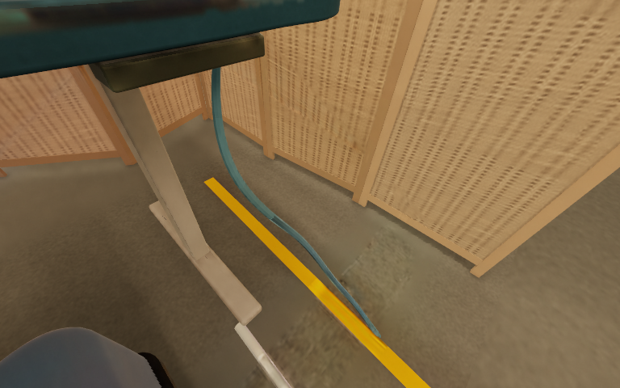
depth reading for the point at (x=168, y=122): 1.215 m
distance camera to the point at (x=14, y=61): 0.115 m
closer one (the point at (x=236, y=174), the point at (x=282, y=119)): the point at (x=236, y=174)
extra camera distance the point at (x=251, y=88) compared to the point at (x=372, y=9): 0.413 m
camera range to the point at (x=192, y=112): 1.326 m
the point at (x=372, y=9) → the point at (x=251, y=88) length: 0.580 m
